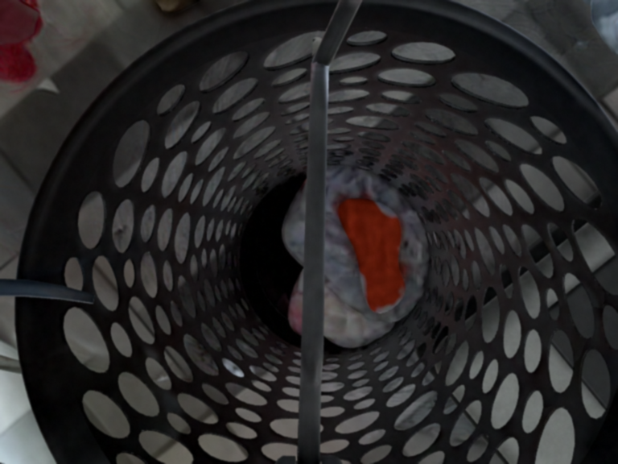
**If I'm looking through this camera, how far away is point (518, 41)?**
355 millimeters.

**Does the light garment @ (350, 321) lie farther from the camera than point (352, 43)? (yes/no)**
yes

**The black laundry basket @ (184, 56) or point (249, 192): which one is farther away from the camera?**
That would be point (249, 192).

**How far from the camera would you say the orange garment @ (381, 242) is?**
The depth is 817 millimeters.

